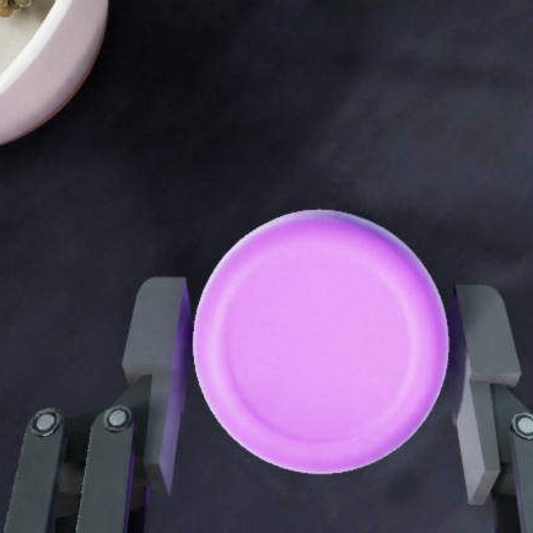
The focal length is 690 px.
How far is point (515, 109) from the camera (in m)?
0.21
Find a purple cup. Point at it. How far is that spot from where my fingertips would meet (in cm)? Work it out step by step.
Where the fingertips would meet: at (320, 313), depth ≈ 13.4 cm
Purple cup: at (337, 302), depth ≈ 11.5 cm
Forward = object depth − fingertip depth = 11.5 − 13.4 = -1.9 cm
Right of the fingertips ≈ 0.2 cm
Down from the fingertips ≈ -0.4 cm
Straight-line distance = √(forward² + right² + down²) = √((-1.9)² + 0.2² + (-0.4)²) = 2.0 cm
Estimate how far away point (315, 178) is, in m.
0.21
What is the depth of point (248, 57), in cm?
21.7
